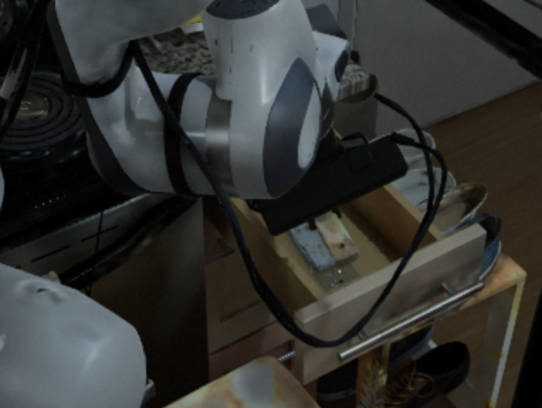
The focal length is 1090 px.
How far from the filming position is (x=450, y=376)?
192.0cm

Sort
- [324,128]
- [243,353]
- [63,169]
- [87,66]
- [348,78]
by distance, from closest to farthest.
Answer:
[87,66] → [324,128] → [63,169] → [348,78] → [243,353]

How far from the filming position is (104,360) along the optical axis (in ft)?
2.105

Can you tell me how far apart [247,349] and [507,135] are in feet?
3.973

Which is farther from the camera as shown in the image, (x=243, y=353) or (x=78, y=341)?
(x=243, y=353)

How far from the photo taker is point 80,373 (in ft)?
2.071

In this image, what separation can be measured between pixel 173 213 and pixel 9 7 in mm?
403

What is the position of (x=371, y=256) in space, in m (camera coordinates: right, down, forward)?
(0.123, 0.064, 1.335)

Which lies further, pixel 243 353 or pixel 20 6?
pixel 243 353

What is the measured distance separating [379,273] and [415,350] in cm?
86.6

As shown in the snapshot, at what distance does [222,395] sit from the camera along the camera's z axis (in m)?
1.133

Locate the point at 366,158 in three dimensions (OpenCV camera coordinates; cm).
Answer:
(8.4, -4.0, 94.6)

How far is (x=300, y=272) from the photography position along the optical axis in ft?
3.976

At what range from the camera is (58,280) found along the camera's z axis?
114.4 cm

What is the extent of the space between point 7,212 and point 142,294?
0.240 meters

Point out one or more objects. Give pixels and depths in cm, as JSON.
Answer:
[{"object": "black shoe", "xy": [447, 376], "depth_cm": 191.6}]

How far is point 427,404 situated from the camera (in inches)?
76.42

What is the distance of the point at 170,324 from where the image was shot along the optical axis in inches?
54.17
